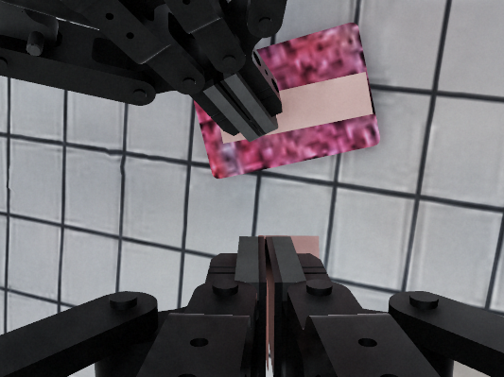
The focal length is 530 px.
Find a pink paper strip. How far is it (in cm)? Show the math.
Location: (301, 98)
Edges: (311, 84), (320, 124)
Span in the image = sqrt((320 - 311)^2 + (124 - 84)^2) = 41 px
Actual span: about 1.9 cm
Depth = focal length * actual span / span in the image = 530 * 1.9 / 41 = 24.6 cm
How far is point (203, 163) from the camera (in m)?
0.271
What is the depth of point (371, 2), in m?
0.236
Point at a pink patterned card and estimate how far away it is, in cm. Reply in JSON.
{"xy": [325, 49], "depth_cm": 24.2}
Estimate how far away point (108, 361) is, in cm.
9.1
